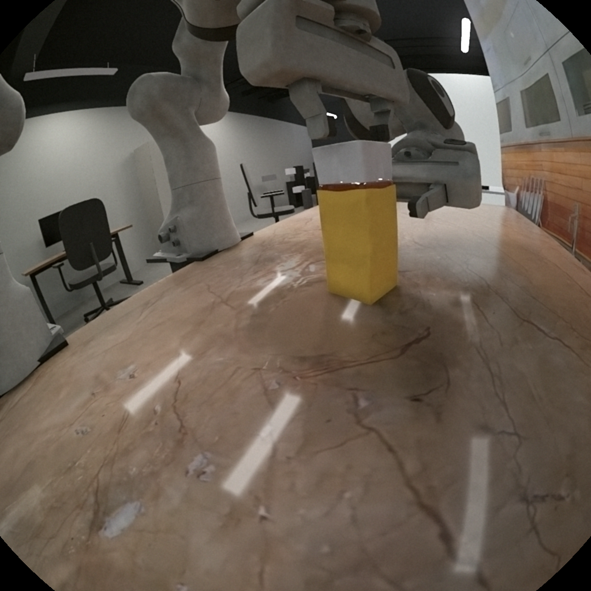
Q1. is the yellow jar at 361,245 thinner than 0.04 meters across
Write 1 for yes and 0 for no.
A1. 0

